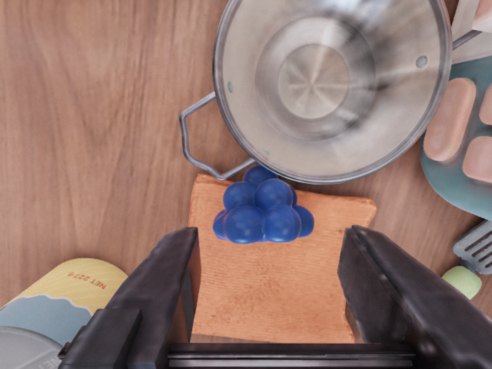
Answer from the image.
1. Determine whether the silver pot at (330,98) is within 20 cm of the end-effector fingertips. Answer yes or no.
Yes.
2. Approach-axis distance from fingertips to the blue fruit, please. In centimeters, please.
1.8
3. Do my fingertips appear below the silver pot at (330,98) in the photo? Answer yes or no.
Yes.
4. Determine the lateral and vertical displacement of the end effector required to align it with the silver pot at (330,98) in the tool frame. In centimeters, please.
3.6 right and 5.1 up
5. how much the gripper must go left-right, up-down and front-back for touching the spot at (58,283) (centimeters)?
10.8 left, 3.9 down and 2.4 forward
